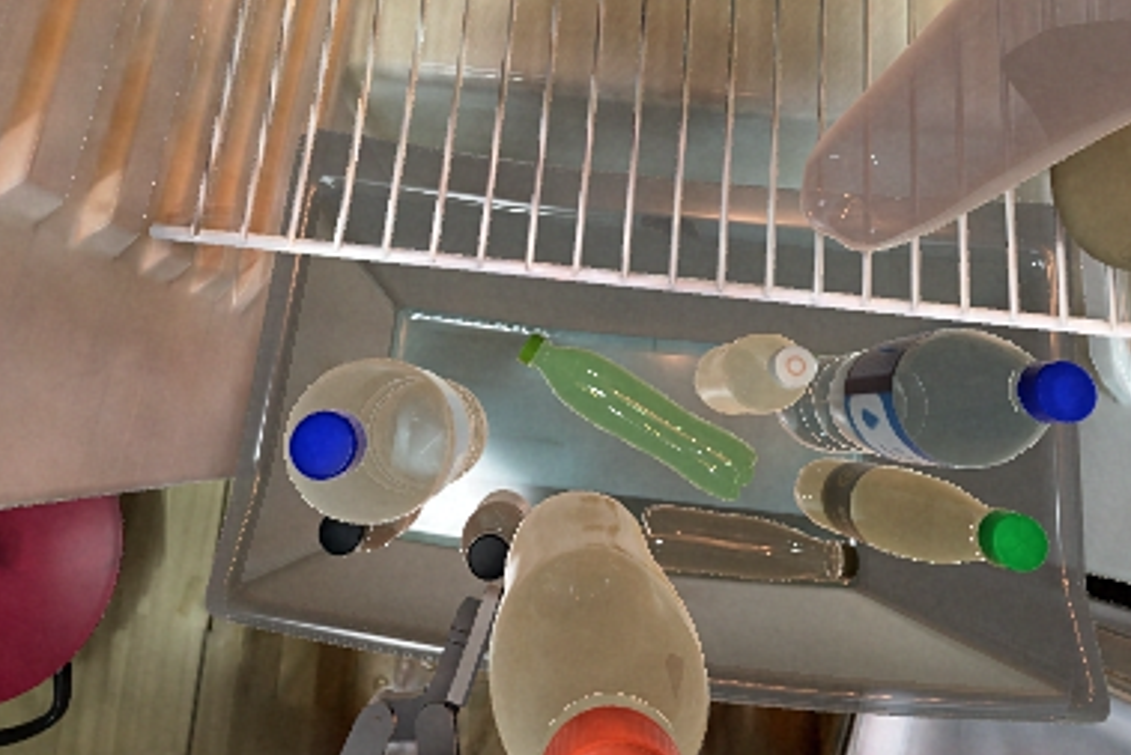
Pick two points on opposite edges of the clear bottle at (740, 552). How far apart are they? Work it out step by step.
Actual size ≈ 4.9 cm
Edges: (738, 575), (745, 516)
Size in pixels = √((745 − 738)² + (575 − 516)²) = 59 px
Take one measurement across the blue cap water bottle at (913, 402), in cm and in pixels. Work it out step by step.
Actual size ≈ 7.9 cm
Edges: (913, 337), (913, 462)
Size in pixels = 462 − 337 = 125 px
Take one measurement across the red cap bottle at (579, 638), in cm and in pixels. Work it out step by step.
Actual size ≈ 6.0 cm
Edges: (489, 651), (692, 623)
Size in pixels = √((692 − 489)² + (651 − 623)²) = 205 px
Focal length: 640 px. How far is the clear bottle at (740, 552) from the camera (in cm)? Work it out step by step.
Distance = focal length × actual size ÷ size in pixels = 640 × 4.9 ÷ 59 = 53.2 cm
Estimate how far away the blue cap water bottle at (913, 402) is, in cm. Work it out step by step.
Distance = focal length × actual size ÷ size in pixels = 640 × 7.9 ÷ 125 = 40.4 cm
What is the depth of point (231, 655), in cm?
66.4
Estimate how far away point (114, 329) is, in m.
0.28
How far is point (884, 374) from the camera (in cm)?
40.4
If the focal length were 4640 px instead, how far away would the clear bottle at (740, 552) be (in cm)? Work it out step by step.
Distance = focal length × actual size ÷ size in pixels = 4640 × 4.9 ÷ 59 = 385.4 cm
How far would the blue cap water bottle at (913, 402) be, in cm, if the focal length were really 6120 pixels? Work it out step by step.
Distance = focal length × actual size ÷ size in pixels = 6120 × 7.9 ÷ 125 = 386.8 cm
